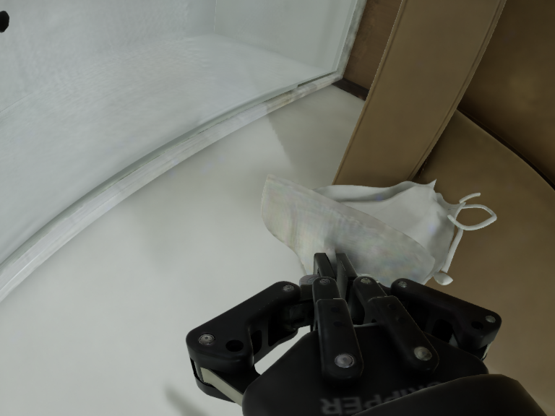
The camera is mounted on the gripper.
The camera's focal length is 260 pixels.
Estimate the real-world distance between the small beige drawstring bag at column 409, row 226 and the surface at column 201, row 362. ~20.6 centimetres
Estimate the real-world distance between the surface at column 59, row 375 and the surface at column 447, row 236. ~51.5 centimetres
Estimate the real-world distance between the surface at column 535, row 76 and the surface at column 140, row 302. ~74.6 centimetres
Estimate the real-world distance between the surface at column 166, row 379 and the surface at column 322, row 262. ~28.4 centimetres
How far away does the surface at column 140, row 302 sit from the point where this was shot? ~32.4 centimetres
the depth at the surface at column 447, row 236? ~20.6 centimetres
